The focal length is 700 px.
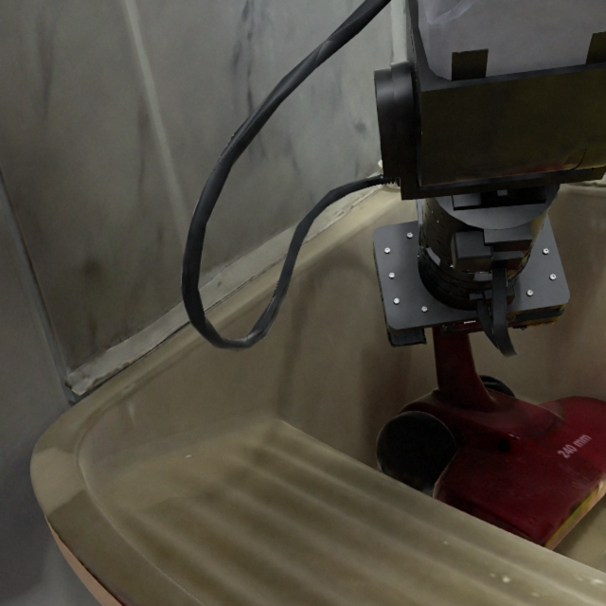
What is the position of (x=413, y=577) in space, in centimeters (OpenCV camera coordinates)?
(4.7, 11.7, 29.8)

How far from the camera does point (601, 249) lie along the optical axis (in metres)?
0.499

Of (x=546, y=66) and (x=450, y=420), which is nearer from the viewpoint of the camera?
(x=546, y=66)

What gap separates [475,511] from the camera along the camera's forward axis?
1.276 feet

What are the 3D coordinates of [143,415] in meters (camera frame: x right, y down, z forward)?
(-0.088, 0.062, 0.384)

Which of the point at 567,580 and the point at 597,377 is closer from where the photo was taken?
the point at 567,580

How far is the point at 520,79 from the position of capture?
0.690ft

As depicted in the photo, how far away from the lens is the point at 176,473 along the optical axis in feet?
1.206

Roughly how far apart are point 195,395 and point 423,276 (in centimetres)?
14.9

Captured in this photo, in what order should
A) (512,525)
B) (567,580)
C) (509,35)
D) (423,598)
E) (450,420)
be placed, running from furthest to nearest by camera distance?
(450,420) → (512,525) → (567,580) → (423,598) → (509,35)

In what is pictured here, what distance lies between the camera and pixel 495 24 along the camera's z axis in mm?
196

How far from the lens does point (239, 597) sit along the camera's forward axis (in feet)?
0.893

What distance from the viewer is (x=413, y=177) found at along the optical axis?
271mm

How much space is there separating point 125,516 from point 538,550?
0.192 m

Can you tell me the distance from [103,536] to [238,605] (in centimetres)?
6.3

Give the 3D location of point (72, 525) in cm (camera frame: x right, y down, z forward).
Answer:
(-9.7, 9.4, 29.4)

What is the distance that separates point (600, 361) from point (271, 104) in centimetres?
40.3

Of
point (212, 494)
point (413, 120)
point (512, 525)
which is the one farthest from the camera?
point (512, 525)

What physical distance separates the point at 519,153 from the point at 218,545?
0.206 m

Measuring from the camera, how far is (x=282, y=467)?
0.384 metres

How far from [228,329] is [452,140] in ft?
0.730

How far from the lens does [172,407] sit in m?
0.398

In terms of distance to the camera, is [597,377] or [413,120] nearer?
[413,120]
